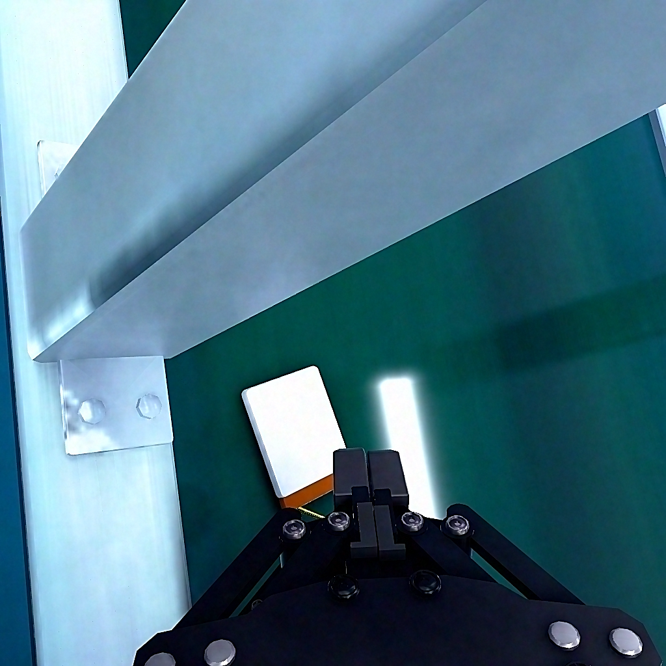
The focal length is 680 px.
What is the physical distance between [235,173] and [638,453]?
0.326m

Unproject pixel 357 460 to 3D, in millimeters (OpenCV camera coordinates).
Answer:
(6, 32, 168)

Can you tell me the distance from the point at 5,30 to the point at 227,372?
120 millimetres

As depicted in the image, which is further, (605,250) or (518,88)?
(605,250)

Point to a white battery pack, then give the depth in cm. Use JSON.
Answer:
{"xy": [289, 412], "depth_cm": 22.4}

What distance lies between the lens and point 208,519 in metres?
0.203

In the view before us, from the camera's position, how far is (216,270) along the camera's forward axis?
12.7 centimetres

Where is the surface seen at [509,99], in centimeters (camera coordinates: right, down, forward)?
(2.1, -2.8, 8.1)

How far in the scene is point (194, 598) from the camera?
0.195 metres

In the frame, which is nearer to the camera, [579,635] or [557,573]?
[579,635]

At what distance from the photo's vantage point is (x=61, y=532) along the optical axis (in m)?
0.172

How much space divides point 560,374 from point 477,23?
289 millimetres

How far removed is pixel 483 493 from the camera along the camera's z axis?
27.8cm

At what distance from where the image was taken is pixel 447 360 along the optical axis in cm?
28.5

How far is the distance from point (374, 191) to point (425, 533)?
0.080 m

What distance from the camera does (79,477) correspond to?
178 mm

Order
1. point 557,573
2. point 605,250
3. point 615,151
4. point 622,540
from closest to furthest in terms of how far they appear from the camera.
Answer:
point 557,573
point 622,540
point 605,250
point 615,151

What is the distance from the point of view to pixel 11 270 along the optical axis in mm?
181
